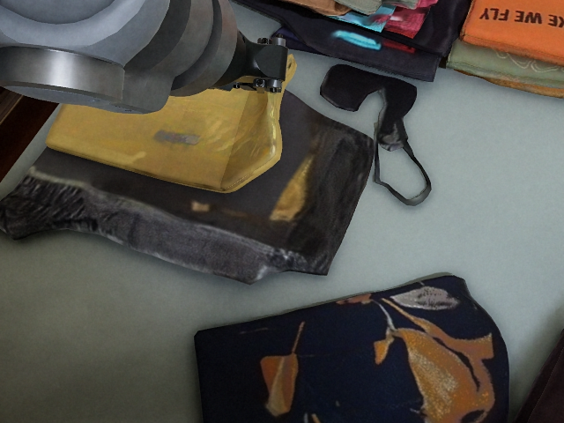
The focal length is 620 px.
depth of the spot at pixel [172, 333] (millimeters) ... 551
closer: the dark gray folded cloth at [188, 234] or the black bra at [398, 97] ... dark gray folded cloth
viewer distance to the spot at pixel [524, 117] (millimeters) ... 680
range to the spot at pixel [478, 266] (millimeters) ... 587
